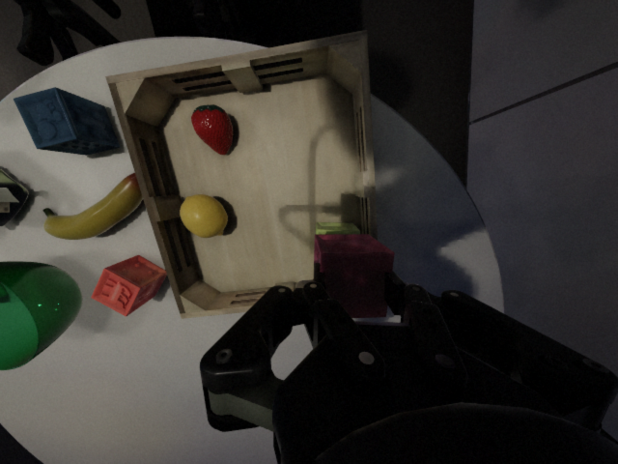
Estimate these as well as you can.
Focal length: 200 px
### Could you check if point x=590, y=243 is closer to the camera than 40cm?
No.

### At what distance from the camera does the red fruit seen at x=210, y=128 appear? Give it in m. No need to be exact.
About 0.23m.

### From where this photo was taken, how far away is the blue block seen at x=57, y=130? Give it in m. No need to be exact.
About 0.23m.

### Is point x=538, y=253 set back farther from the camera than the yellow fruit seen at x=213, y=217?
Yes.

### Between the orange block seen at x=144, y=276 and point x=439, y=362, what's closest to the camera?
Point x=439, y=362.

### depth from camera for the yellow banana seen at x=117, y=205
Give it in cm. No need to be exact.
About 27cm.

